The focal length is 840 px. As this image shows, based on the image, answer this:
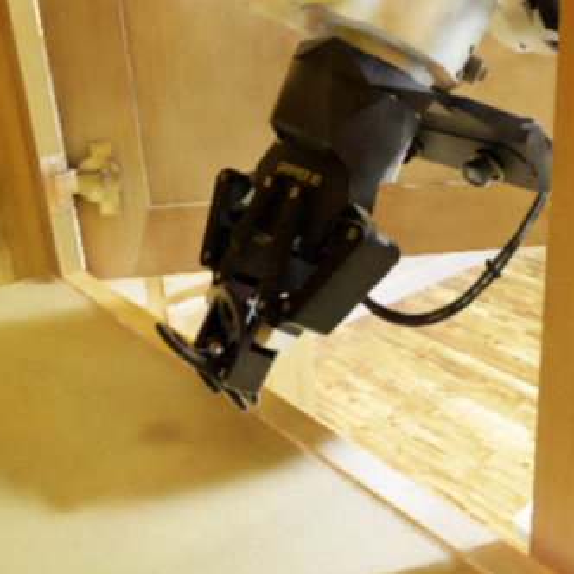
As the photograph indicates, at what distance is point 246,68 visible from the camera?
604 millimetres

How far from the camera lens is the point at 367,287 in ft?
1.273

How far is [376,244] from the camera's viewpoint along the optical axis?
373 millimetres

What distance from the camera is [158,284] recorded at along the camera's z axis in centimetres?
222.7

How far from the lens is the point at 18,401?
489 mm

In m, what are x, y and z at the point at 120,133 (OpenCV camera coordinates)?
(-0.125, -0.114, 0.618)

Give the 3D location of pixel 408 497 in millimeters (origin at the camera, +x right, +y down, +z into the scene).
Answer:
(55, 96, 386)

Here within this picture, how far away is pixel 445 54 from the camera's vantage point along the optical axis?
0.390 meters

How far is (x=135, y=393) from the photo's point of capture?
49.0cm

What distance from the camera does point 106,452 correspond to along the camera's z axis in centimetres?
43.8

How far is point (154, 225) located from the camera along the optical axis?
650mm

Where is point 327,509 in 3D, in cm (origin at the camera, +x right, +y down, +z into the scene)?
(1.8, 10.2, 38.6)
